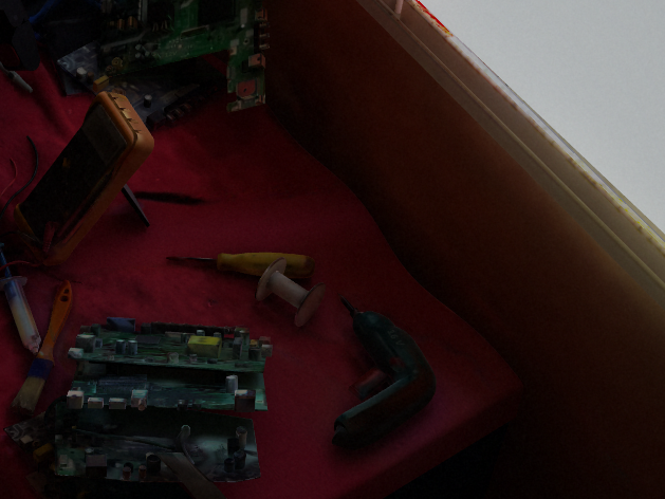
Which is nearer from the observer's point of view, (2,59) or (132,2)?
(2,59)

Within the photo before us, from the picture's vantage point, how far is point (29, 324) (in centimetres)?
198.1

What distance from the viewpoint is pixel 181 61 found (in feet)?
7.414

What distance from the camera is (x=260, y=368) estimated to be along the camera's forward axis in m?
1.905

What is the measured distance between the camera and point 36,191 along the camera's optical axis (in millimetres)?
2058

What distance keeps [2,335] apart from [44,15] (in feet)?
1.620

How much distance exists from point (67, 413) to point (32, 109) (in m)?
0.498

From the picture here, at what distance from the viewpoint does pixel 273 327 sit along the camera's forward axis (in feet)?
6.737

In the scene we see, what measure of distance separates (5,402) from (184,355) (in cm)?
19.0

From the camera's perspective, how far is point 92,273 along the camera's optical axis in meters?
2.062

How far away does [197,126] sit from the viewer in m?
2.237

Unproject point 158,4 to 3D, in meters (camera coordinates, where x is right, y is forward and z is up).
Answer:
(-0.208, 2.247, 0.292)

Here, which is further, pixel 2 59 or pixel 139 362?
pixel 2 59

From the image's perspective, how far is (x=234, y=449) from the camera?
1.831m

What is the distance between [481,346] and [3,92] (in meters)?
0.644

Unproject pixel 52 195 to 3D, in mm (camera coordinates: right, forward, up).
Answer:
(-304, 2041, 59)

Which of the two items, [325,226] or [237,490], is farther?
[325,226]
